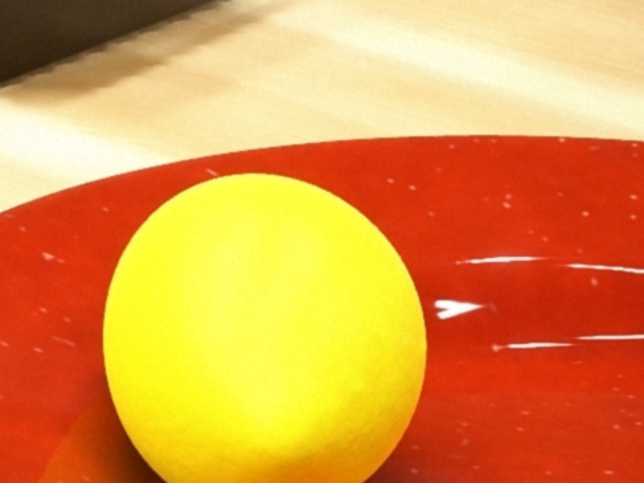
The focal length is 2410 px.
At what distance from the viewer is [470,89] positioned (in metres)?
0.57

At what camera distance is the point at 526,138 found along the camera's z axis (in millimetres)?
444

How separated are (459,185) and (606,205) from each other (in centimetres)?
2.6

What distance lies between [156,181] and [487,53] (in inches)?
8.42

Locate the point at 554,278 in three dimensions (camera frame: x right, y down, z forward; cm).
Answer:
(4.0, 0.6, 41.3)

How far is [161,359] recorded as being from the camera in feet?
1.03

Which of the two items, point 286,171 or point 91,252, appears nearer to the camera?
point 91,252

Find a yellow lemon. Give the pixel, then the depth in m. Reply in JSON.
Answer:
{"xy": [257, 356], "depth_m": 0.308}

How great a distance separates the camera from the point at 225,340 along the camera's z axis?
31.0 cm

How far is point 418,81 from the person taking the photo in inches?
22.65

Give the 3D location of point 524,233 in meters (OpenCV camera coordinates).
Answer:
(0.035, -0.001, 0.420)

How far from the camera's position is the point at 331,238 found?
1.053 ft

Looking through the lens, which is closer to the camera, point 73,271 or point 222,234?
point 222,234

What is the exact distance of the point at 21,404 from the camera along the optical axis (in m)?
0.33

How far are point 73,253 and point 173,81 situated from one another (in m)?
0.18

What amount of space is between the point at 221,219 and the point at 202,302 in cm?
1.4

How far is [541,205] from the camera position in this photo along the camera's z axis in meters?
0.43

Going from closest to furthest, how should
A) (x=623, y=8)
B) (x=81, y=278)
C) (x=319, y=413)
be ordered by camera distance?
(x=319, y=413) < (x=81, y=278) < (x=623, y=8)
